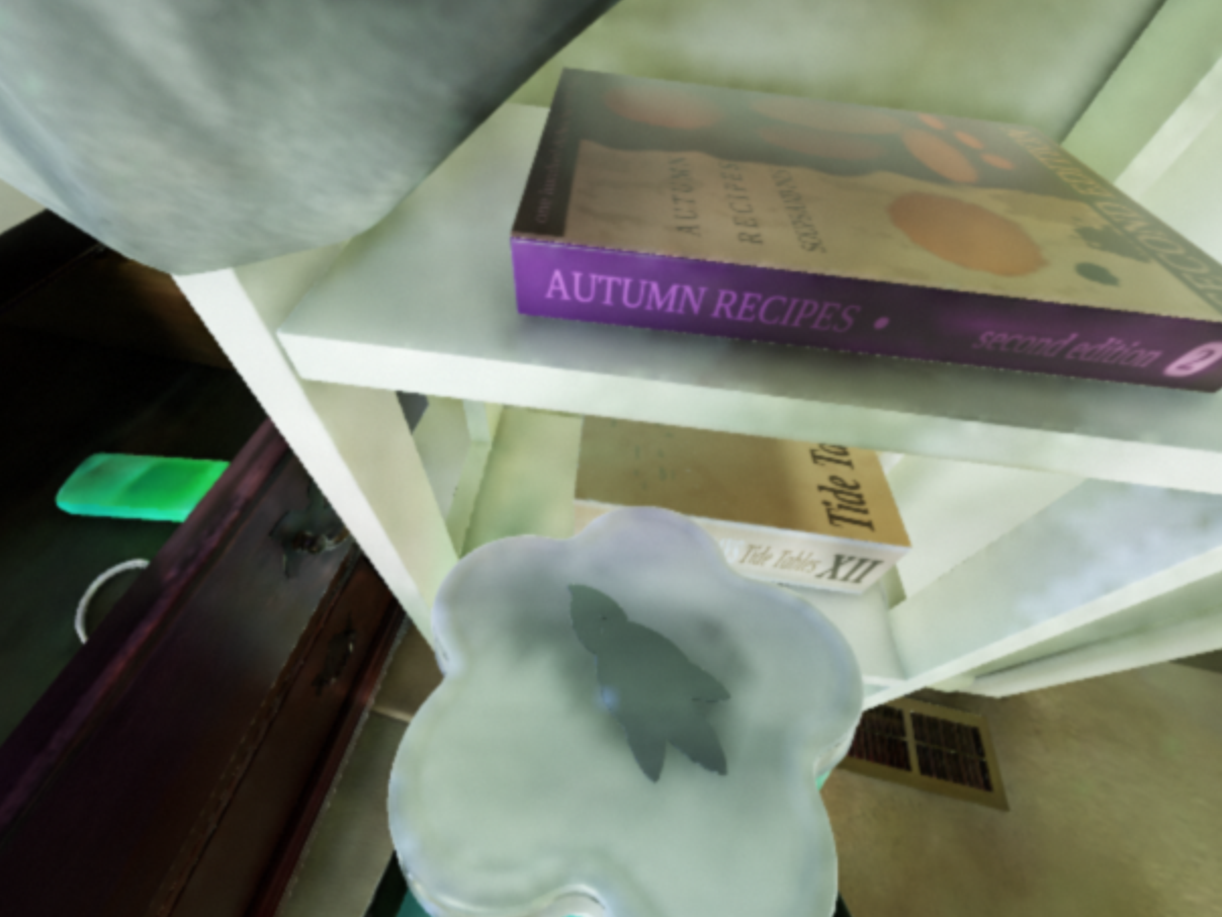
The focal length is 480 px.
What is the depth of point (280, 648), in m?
0.24
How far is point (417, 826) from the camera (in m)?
0.09
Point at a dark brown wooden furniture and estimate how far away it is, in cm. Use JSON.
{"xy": [290, 752], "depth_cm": 58.3}
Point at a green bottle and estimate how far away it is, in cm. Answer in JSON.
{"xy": [148, 496], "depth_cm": 26.4}
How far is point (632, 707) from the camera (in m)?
0.11
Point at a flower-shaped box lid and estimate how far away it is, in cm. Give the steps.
Pixel: (696, 764)
Opposite edges: (427, 700), (821, 799)
Size in pixels = sqrt((821 - 427)^2 + (799 - 700)^2) = 406 px
Actual size ≈ 8.4 cm
Depth = focal length * actual size / size in pixels = 480 * 8.4 / 406 = 9.9 cm
